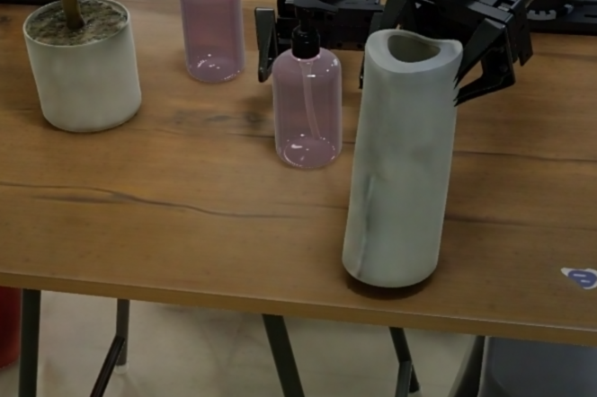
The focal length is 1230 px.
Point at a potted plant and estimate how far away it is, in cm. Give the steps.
Pixel: (93, 52)
Opposite edges: (29, 15), (121, 3)
Span in the image = √((121 - 29)² + (15 - 3)²) = 93 px
True span ≈ 9.4 cm
Depth = focal length × true span / span in the image = 1230 × 9.4 / 93 = 124.3 cm
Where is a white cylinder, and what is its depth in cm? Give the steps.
Pixel: (399, 209)
Opposite edges: (388, 287), (416, 33)
Span in the image = √((416 - 388)² + (287 - 33)²) = 256 px
True span ≈ 21.2 cm
Depth = focal length × true span / span in the image = 1230 × 21.2 / 256 = 101.9 cm
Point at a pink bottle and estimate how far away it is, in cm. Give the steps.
Pixel: (306, 125)
Opposite edges: (274, 107), (341, 107)
Span in the image = 341 - 274 = 67 px
True span ≈ 6.3 cm
Depth = focal length × true span / span in the image = 1230 × 6.3 / 67 = 115.7 cm
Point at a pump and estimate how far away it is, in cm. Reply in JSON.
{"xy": [307, 38], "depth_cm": 111.5}
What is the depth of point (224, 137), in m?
1.241
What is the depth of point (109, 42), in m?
1.209
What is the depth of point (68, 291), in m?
1.102
